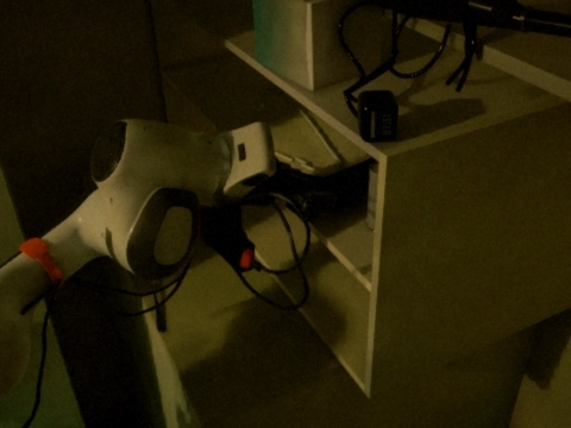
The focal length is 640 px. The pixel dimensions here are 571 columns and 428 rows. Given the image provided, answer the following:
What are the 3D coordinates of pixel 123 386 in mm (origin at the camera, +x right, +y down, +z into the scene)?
(-461, 491, 1813)

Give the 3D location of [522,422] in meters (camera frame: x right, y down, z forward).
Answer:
(0.459, 0.404, 1.261)

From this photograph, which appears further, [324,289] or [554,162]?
[324,289]

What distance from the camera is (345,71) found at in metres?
0.824

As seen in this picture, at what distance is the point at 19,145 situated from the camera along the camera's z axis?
4.368ft

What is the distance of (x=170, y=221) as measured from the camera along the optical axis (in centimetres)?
70.5

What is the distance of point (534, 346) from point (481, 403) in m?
0.144

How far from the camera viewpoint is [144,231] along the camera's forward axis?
2.283 ft

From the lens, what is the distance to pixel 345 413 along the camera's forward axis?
1008mm

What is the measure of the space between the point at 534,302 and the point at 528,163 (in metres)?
0.271

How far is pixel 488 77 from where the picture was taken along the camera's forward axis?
82.5 centimetres

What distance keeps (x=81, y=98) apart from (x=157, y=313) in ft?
1.833

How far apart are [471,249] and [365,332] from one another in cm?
23.2

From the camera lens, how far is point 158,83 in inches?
55.40

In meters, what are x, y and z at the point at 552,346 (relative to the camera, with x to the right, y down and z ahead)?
(0.462, 0.230, 1.130)

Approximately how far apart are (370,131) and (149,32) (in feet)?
2.676

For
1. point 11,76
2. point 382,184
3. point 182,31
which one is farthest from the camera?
point 182,31

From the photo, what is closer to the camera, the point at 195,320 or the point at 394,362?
the point at 394,362

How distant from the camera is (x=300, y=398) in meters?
0.935

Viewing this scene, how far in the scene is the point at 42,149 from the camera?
135.8 cm

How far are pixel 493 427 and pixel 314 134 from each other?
680 millimetres

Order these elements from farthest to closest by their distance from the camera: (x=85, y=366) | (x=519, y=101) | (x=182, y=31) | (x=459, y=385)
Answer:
(x=85, y=366)
(x=182, y=31)
(x=459, y=385)
(x=519, y=101)

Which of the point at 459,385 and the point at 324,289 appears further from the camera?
the point at 459,385
